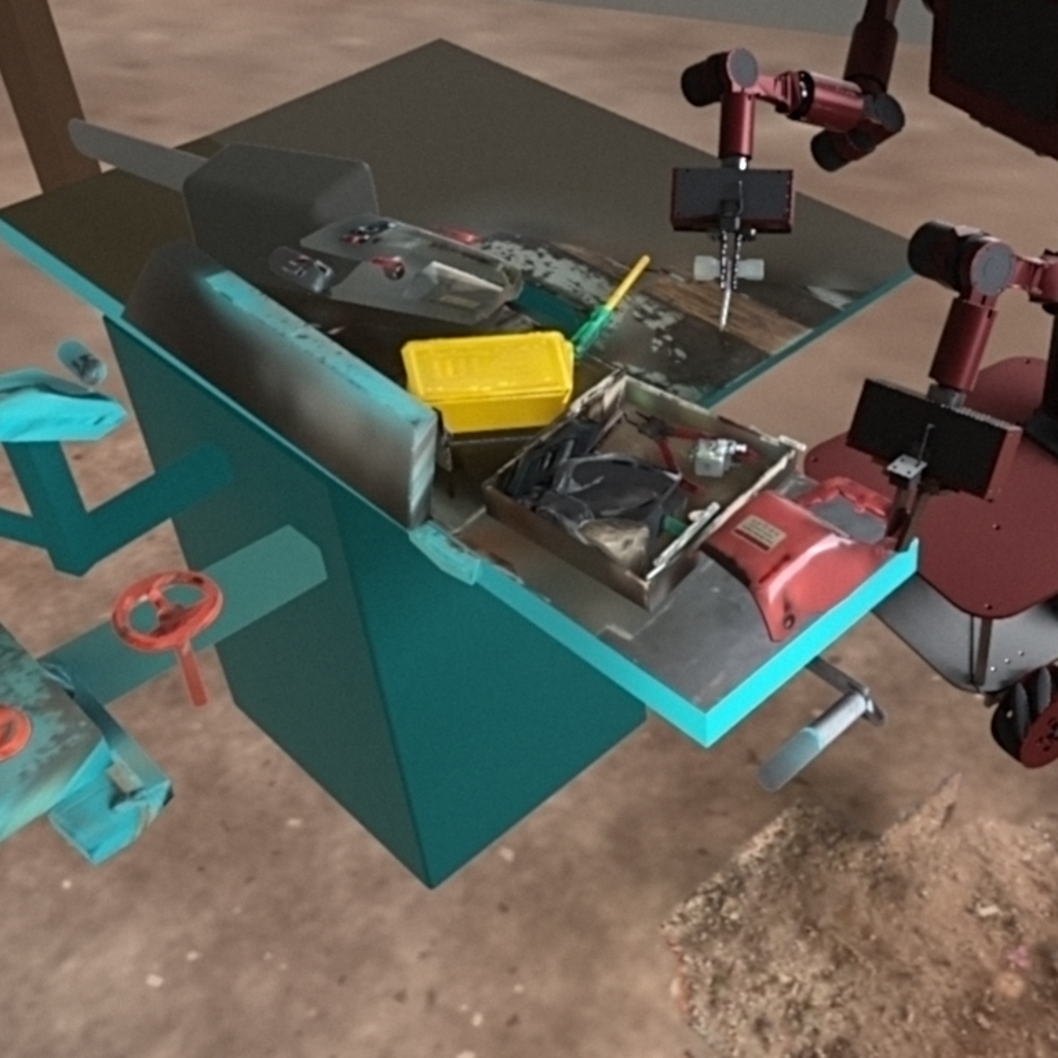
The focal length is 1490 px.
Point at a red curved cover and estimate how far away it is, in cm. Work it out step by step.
Pixel: (802, 544)
Edges: (757, 494), (851, 594)
Size in pixels = √((851 - 757)² + (594 - 494)²) = 137 px
Physical size ≈ 13.6 cm
Distance from the camera = focal length · physical size / size in pixels = 1490 · 13.6 / 137 = 147.9 cm
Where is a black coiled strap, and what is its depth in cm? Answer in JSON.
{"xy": [663, 477], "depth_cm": 165.7}
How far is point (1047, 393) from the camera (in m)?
2.725
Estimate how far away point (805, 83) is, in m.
2.089
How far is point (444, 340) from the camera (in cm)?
184.8
